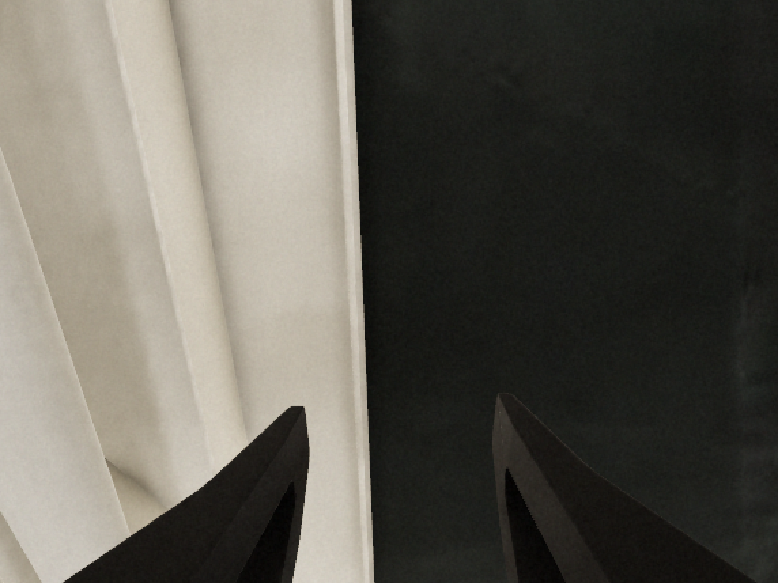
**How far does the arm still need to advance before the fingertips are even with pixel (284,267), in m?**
0.105 m

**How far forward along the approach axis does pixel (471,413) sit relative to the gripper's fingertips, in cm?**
10.7 cm

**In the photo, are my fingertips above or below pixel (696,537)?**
above

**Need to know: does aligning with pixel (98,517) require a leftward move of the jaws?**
yes

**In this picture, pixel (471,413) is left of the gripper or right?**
right

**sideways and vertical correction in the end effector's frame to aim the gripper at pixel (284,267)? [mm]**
47 mm left, 17 mm down

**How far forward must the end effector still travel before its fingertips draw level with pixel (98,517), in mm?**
44 mm

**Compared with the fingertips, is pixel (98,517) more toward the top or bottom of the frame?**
bottom

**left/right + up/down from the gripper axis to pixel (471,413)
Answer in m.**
0.028 m right, 0.095 m down

